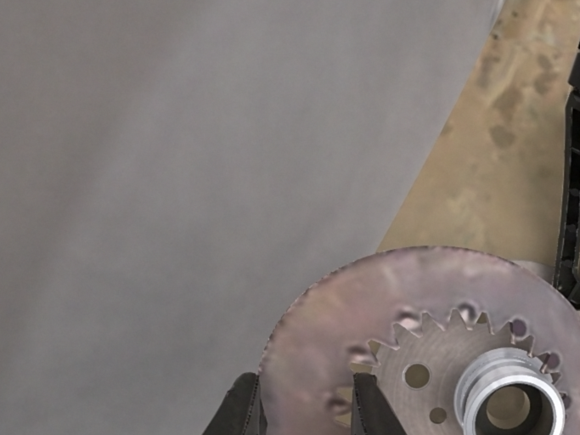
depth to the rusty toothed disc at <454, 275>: 10.0 cm.
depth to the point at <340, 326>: 9.8 cm.
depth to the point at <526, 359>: 13.0 cm.
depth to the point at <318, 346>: 9.8 cm.
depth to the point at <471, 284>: 10.0 cm.
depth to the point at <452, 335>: 14.8 cm.
